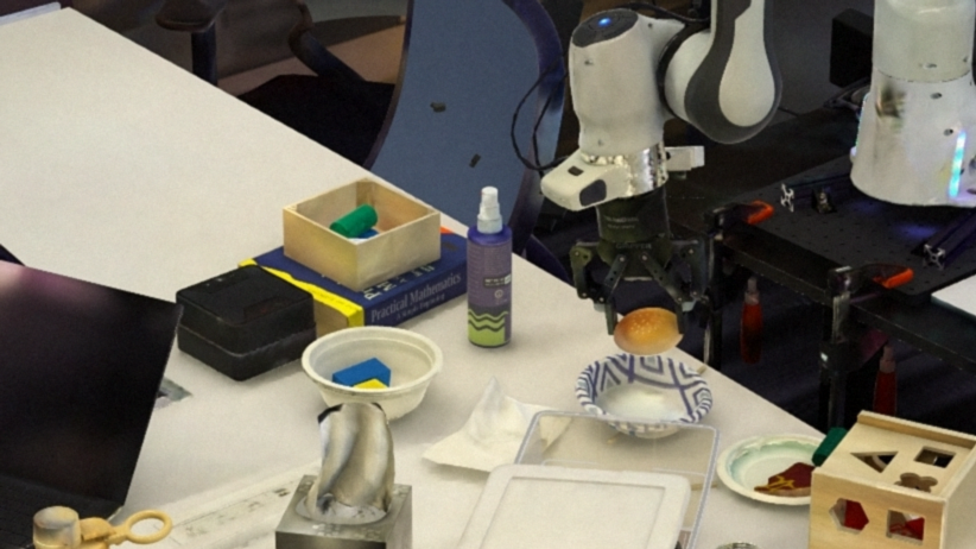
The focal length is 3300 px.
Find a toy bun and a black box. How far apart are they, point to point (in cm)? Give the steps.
Toy bun: at (641, 333), depth ≈ 347.3 cm
Black box: at (270, 313), depth ≈ 368.4 cm
Gap in the image plane ≈ 41.4 cm
Depth gap = 368.4 - 347.3 = 21.1 cm
Total distance = √(gap in the image plane² + depth gap²) = √(41.4² + 21.1²) = 46.5 cm
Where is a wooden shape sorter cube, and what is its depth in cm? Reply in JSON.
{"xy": [948, 509], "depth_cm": 322.3}
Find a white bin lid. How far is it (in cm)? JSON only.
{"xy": [595, 531], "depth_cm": 317.9}
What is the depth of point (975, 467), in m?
3.286
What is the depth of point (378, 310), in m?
3.783
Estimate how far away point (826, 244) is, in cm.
366.6
